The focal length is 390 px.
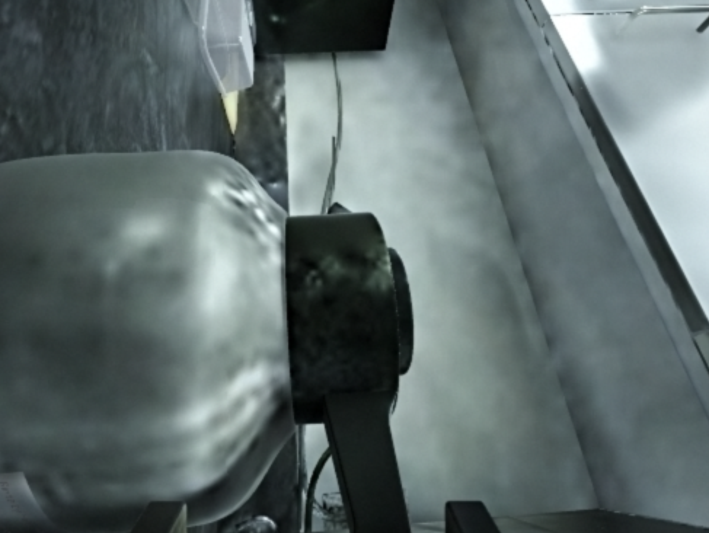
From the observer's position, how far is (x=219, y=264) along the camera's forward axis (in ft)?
0.401

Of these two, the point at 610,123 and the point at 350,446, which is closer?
the point at 350,446

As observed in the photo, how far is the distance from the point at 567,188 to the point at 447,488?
17.71 inches

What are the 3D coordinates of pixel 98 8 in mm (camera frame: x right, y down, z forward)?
(-174, -176, 237)

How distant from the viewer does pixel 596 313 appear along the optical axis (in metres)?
0.554

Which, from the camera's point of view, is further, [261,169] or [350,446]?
[261,169]

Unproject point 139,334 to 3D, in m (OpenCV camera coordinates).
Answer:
(-0.062, 0.019, 0.108)

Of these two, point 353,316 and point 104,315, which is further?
point 353,316

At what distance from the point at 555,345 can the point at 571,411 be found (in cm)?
9.3

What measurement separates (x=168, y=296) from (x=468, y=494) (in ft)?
1.933

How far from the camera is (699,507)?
0.445 meters

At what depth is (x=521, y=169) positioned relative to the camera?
68.8 centimetres

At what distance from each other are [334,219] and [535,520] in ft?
1.415

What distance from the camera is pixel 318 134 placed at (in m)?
0.792

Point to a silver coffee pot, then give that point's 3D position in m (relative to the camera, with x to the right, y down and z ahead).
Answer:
(169,300), at (-0.055, 0.010, 0.111)

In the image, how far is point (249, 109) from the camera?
782 millimetres

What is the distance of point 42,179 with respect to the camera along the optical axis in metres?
0.126

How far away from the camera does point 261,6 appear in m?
0.728
